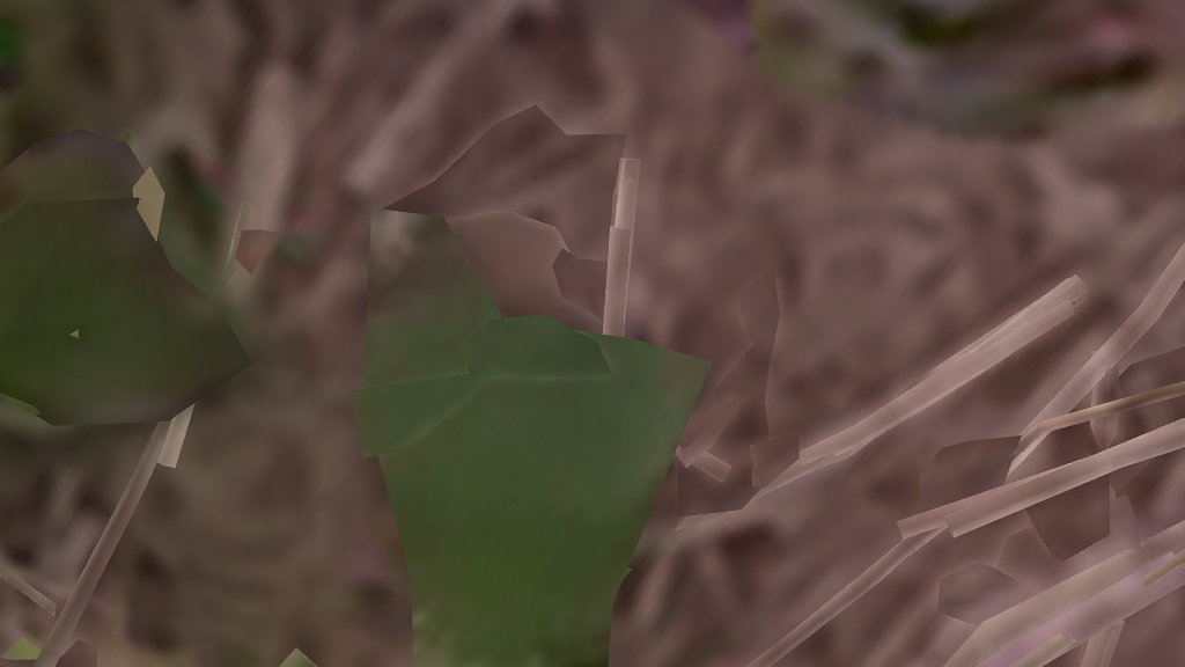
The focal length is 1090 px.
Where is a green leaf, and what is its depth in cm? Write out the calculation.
Position in the image: (543, 438)
Edge pixels: (357, 432), (667, 470)
Span in pixels = sqrt((667 - 357)^2 + (470 - 432)^2) = 312 px
Actual span ≈ 4.5 cm
Distance = focal length * actual span / span in pixels = 1090 * 4.5 / 312 = 15.7 cm
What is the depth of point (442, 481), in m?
0.15
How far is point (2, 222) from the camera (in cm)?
14.9
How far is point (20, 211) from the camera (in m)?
0.15
